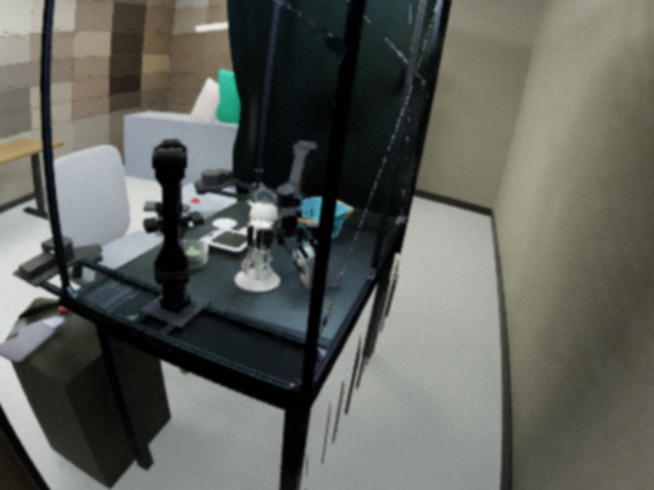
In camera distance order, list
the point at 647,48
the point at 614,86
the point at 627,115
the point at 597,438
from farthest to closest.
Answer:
1. the point at 614,86
2. the point at 627,115
3. the point at 647,48
4. the point at 597,438

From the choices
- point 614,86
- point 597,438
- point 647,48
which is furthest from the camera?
point 614,86

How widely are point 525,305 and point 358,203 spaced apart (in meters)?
1.112

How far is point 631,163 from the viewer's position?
1.083m

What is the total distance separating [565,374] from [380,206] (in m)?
1.094

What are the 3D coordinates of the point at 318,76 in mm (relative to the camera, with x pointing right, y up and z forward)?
(-43, 772, 1769)

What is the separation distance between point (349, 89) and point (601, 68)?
168.4 centimetres

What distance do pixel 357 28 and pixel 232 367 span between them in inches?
28.01

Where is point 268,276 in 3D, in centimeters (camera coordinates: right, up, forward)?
(-17.7, -9.4, 121.6)

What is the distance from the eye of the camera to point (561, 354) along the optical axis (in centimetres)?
133.2

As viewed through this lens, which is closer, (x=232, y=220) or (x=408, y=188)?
(x=232, y=220)

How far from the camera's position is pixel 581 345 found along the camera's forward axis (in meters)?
1.169

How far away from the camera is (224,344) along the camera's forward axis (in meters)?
0.956

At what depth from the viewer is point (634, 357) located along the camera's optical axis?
2.626 ft

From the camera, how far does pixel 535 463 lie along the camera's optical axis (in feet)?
3.874

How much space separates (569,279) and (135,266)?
164.4cm

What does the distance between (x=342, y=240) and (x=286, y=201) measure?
0.377 meters

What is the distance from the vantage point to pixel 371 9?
157.5 centimetres

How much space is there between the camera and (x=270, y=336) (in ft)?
3.277

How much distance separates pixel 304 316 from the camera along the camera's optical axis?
110.3 centimetres

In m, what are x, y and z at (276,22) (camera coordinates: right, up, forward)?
(-0.238, 1.043, 1.711)

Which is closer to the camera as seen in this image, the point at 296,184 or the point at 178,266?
the point at 178,266

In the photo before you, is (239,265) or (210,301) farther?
(239,265)
